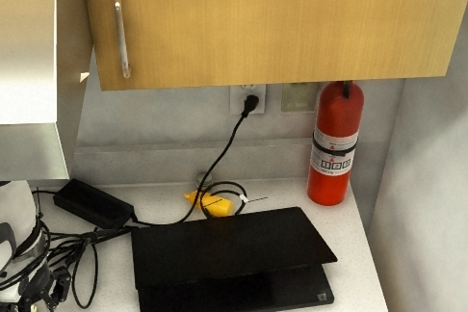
What's the camera's distance to the fire extinguisher seen at (325, 155)? (Unit: m) No need to be exact. Digits only.
Answer:
1.2
Depth of the yellow mustard bottle seen at (227, 206) from the viewer? (Unit: m) No need to be exact. Digits only.
Answer:
1.3
Does a 0.1 m opening suffice to grasp the laptop power adapter seen at (90, 197) across its width? (yes/no)
Answer:
yes
